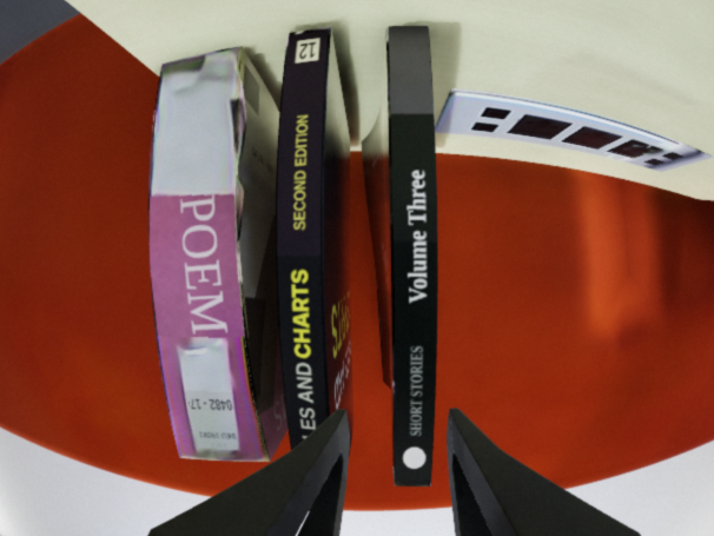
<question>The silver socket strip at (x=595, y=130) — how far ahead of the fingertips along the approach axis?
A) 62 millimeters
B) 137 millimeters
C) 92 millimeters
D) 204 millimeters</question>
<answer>B</answer>
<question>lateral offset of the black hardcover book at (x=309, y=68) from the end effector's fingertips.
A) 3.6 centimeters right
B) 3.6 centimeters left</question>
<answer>B</answer>
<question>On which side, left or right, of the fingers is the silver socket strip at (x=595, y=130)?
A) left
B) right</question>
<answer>B</answer>
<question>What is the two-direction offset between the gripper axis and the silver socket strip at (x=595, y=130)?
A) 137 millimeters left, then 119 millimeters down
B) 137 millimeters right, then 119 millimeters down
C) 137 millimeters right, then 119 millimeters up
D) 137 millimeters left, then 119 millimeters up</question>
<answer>C</answer>
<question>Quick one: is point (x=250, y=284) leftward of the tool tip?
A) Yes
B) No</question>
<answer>A</answer>
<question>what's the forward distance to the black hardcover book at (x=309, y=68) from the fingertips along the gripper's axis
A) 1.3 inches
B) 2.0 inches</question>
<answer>B</answer>
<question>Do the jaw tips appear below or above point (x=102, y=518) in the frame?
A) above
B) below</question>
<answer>A</answer>
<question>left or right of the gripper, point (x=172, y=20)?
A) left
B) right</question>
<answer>A</answer>
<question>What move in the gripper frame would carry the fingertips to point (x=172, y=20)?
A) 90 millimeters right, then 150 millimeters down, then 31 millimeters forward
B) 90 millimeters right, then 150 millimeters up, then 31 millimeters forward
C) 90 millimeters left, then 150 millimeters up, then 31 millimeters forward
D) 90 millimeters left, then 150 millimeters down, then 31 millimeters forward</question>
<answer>C</answer>
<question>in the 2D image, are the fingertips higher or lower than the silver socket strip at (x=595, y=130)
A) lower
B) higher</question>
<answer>A</answer>
